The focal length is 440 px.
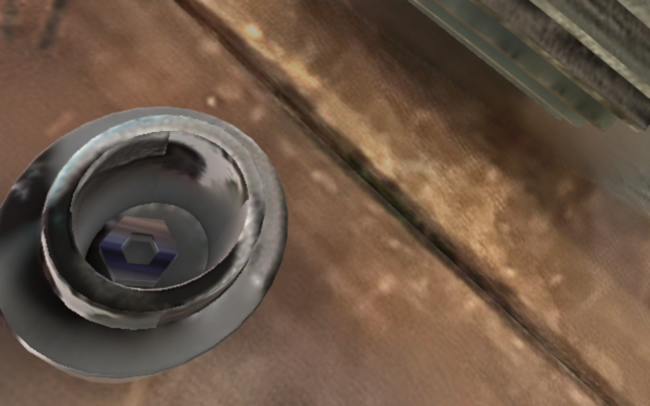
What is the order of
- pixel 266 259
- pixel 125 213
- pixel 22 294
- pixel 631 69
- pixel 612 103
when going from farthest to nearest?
pixel 612 103, pixel 631 69, pixel 125 213, pixel 266 259, pixel 22 294

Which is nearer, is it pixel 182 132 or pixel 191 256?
pixel 182 132

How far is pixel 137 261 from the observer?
13.4cm

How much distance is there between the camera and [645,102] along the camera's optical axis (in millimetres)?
186

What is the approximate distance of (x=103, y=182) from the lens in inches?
4.20

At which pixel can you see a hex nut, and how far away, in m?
(134,276), 0.124 m

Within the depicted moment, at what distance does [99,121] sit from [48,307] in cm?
4.6

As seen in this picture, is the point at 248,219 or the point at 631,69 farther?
the point at 631,69

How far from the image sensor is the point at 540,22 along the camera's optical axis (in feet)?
0.57

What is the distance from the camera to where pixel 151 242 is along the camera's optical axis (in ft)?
0.44

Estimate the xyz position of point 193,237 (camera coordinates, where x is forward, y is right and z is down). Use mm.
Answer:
(144, -42, 11)

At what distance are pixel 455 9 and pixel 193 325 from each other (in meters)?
0.17

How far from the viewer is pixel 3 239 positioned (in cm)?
9.4

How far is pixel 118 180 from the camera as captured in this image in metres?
0.11

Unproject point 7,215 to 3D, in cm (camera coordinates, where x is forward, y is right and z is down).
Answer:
(9.6, -6.8, 0.3)

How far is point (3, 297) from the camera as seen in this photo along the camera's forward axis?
0.09m

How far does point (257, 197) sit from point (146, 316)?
0.117ft

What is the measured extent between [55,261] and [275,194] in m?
0.06
